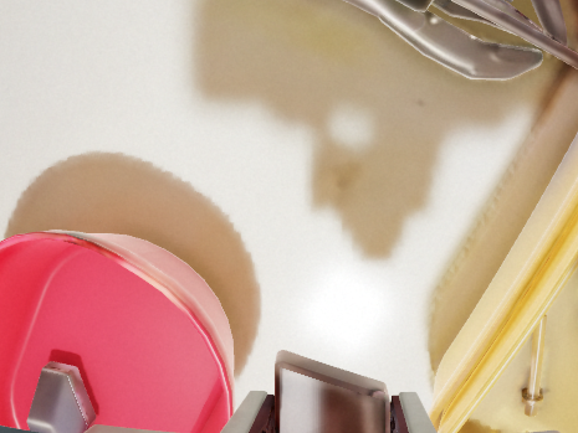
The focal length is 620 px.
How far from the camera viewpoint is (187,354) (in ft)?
1.007

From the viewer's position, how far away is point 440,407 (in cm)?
22.5

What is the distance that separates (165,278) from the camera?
0.799 ft

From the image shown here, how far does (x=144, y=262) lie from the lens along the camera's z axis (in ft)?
0.807

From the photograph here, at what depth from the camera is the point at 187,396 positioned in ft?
1.022

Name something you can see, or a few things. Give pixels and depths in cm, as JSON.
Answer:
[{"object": "yellow tub", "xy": [501, 302], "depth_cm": 22.7}]

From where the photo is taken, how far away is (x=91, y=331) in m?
0.313

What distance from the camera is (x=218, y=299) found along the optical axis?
29.5cm
